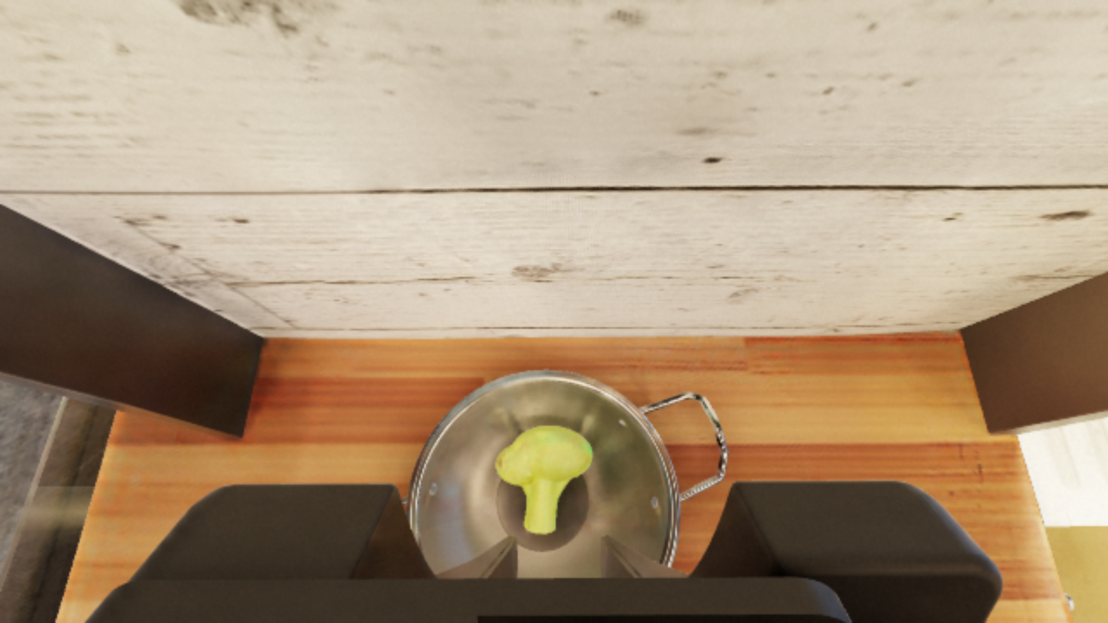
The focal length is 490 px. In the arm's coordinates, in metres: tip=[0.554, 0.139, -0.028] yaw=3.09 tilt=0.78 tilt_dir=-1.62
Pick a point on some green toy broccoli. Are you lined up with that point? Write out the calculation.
Green toy broccoli: at (558, 452)
Going straight down, the gripper lands at: (558, 532)
Gap right in the picture ≈ -0.001 m
Gap up in the picture ≈ 0.030 m
Picture right, in the arm's axes = (cos(yaw), sin(yaw)) = (cos(3.09), sin(3.09)) = (-0.999, 0.052)
Picture up, in the arm's axes = (-sin(yaw), cos(yaw)) = (-0.052, -0.999)
Move = gap right × picture right + gap up × picture up = -0.001 × (-0.999, 0.052) + 0.030 × (-0.052, -0.999) = (-0.001, -0.030) m
Target = tip + move = (0.554, 0.139) + (-0.001, -0.030) = (0.553, 0.109) m
Length of the move = √((-0.001)² + (-0.030)²) = 0.030 m
Lined up (within 0.02 m)? 0.030 ≥ 0.02, so no
